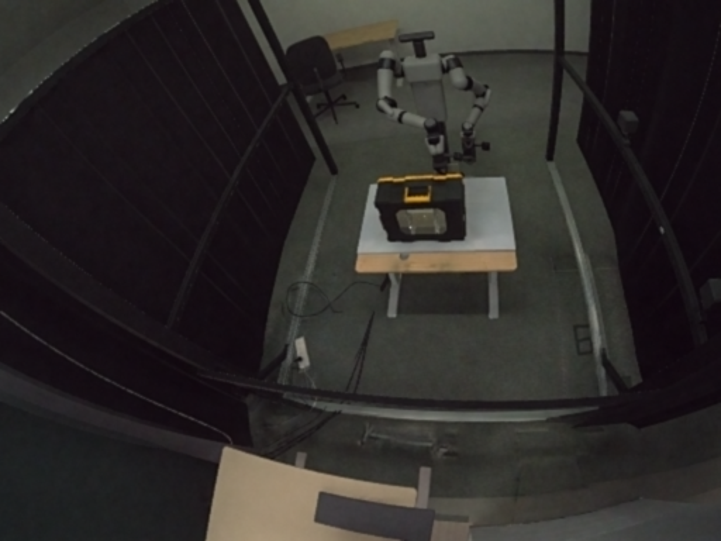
Can you tell how far the spot at pixel 568,392 is from the camera in meters?
1.58 meters.
Which one's further back, the spot at pixel 530,189 or the spot at pixel 104,197?
The spot at pixel 530,189.
If you stretched a string from the spot at pixel 254,209 straight to the spot at pixel 530,189, how long would it be in meters?
2.17 meters.
